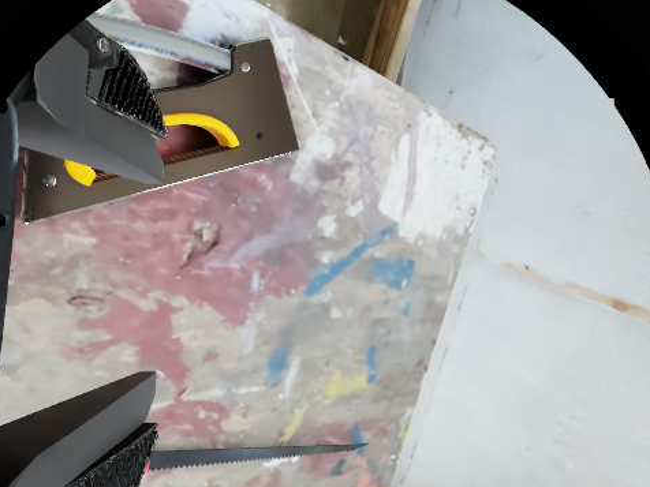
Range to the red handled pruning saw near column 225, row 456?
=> ~334 mm.
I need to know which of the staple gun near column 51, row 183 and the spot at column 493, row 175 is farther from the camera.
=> The spot at column 493, row 175.
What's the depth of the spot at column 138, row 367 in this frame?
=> ~284 mm.
